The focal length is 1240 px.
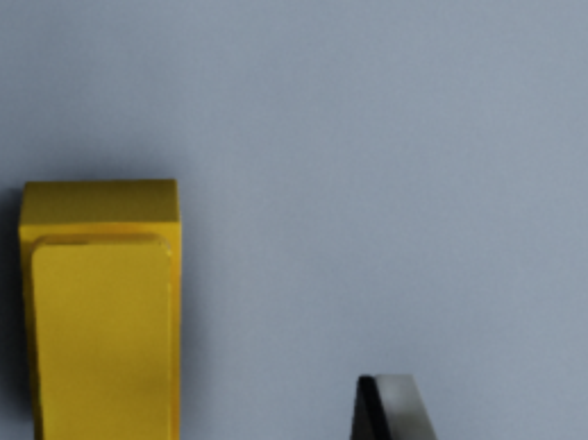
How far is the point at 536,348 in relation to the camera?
0.143 meters

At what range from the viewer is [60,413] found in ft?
0.413

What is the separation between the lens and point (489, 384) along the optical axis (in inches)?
5.70

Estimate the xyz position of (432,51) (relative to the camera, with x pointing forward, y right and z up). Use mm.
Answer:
(125, 13, 16)

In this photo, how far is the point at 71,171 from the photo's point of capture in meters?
0.126

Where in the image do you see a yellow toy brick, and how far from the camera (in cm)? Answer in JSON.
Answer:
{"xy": [87, 248], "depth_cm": 11.7}

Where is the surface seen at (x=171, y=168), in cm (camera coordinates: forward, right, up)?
(12.7, -1.3, 0.5)

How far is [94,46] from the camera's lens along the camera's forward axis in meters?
0.120

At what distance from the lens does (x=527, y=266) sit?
0.138 metres

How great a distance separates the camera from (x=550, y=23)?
12.6cm

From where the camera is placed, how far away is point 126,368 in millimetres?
124
